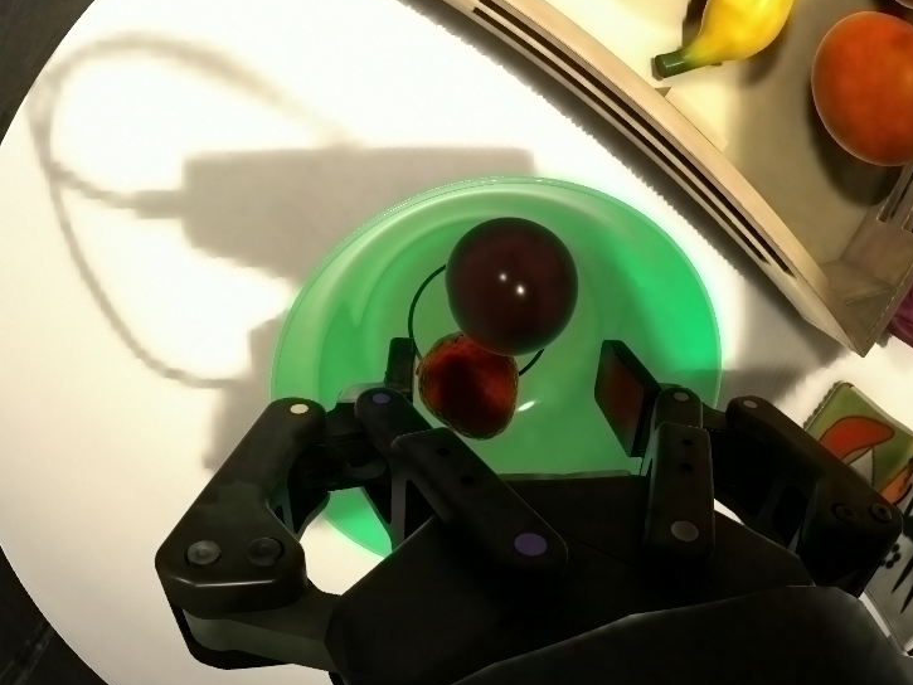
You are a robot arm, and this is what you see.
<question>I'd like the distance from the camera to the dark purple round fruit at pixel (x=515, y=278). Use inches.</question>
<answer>About 6.8 in.</answer>
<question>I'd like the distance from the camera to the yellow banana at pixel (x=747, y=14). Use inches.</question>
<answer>About 5.9 in.</answer>
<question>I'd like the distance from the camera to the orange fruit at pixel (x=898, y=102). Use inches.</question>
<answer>About 5.0 in.</answer>
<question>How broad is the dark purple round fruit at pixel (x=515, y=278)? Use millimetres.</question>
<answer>Something like 49 mm.</answer>
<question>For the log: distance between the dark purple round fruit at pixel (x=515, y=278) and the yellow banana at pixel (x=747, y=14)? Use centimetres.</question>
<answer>It comes to 14.5 cm.</answer>
